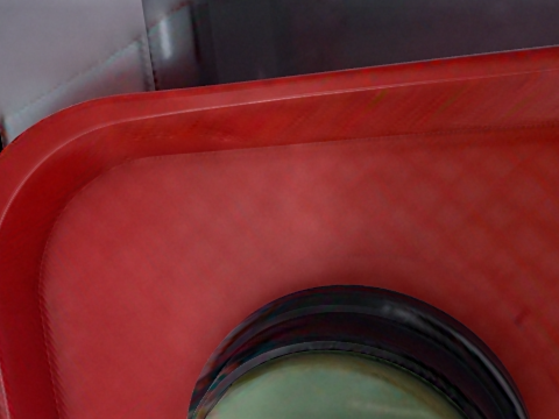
Question: Could you check if the spot at 23,56 is closer to the camera than 500 mm?
Answer: yep

Question: What's the depth to the spot at 522,360 (millimetres)?
Answer: 177 mm

Question: Can you measure the spot at 522,360 to the spot at 23,56 (millimetres)?
Answer: 152 mm

Question: What's the range from the camera to the spot at 250,389 (millimetres)?
Answer: 162 mm

